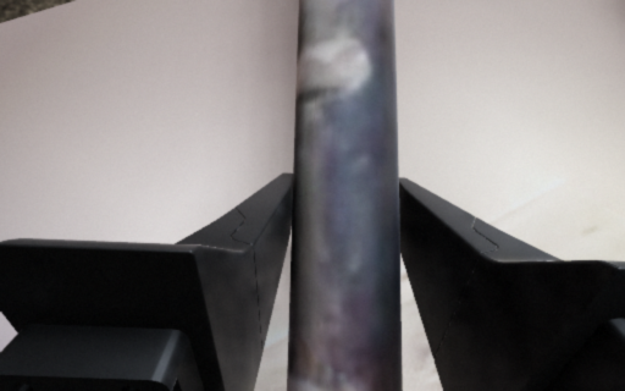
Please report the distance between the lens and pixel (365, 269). 0.080 m.
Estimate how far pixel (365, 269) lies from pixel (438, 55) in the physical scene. 0.145 m.
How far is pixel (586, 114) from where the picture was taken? 0.165 m.
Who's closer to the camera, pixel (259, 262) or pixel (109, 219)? Pixel (259, 262).
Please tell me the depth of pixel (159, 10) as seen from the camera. 0.173 m.
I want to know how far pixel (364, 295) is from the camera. 0.079 m.
